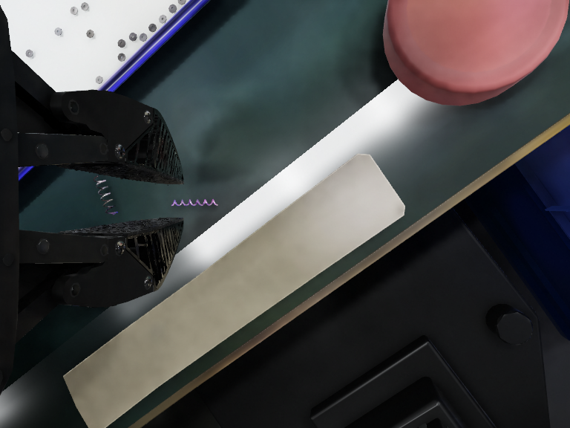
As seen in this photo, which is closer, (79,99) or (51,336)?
(79,99)

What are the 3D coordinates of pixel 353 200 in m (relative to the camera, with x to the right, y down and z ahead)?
(0.037, -0.007, 0.205)

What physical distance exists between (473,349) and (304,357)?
0.944 feet

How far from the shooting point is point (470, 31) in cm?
17.3

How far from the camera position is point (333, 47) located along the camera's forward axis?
21.0 centimetres

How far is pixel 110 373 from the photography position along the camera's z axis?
232 millimetres

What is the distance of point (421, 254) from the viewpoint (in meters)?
0.642

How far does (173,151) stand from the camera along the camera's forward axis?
0.176 meters

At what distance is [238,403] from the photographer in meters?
0.702

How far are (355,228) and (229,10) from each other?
14.6 centimetres

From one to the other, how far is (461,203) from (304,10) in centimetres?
81.2

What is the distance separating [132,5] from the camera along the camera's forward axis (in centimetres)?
22.7

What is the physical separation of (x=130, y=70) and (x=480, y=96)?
182 millimetres

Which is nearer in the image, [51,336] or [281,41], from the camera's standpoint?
[281,41]

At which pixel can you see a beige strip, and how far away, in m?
[257, 262], 0.214 m

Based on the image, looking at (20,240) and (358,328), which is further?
(358,328)

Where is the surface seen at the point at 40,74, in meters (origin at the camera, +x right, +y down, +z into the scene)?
(-0.155, -0.088, 0.239)

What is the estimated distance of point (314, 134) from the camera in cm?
21.3
